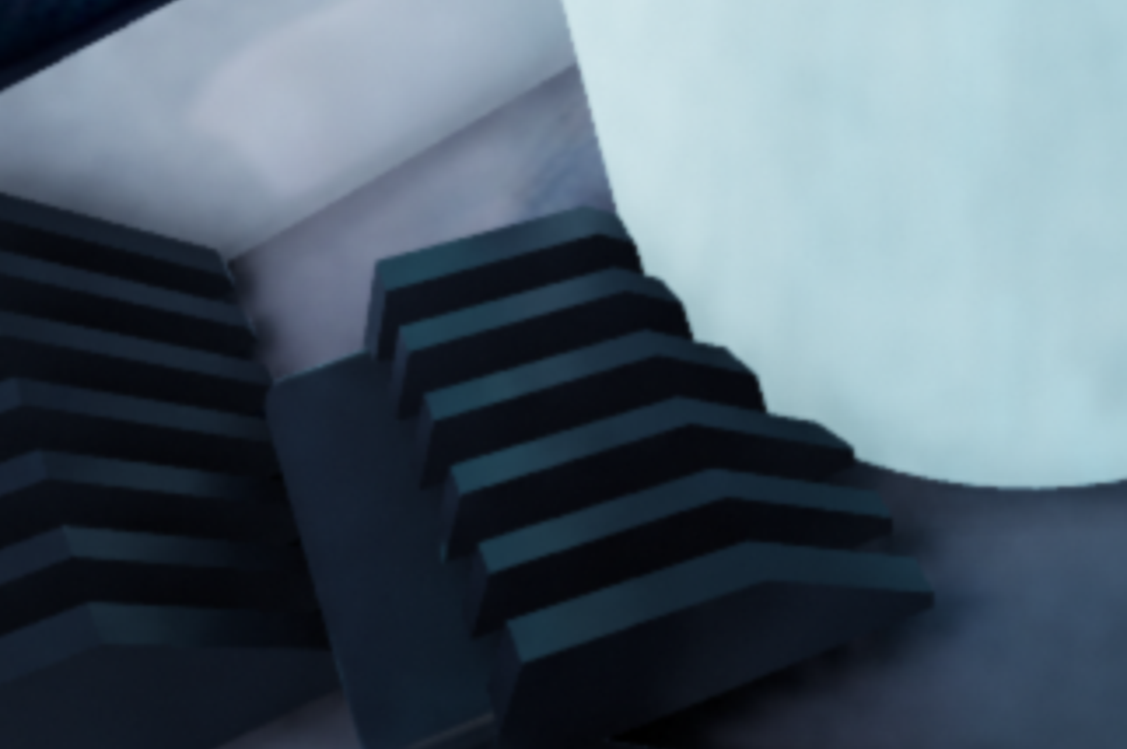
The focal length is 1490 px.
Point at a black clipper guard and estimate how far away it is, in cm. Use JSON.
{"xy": [488, 635], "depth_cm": 9.9}
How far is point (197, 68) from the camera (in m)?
0.12
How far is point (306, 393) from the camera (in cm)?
11.2
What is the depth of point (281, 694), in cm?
10.8
